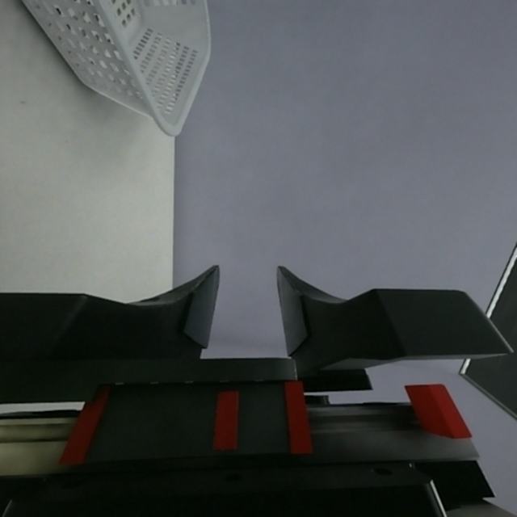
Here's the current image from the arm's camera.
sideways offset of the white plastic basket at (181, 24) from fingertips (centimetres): left: 10.9
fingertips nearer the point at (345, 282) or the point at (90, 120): point at (90, 120)
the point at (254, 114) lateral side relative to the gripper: right
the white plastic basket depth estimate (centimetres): 29.1
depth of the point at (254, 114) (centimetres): 41.1
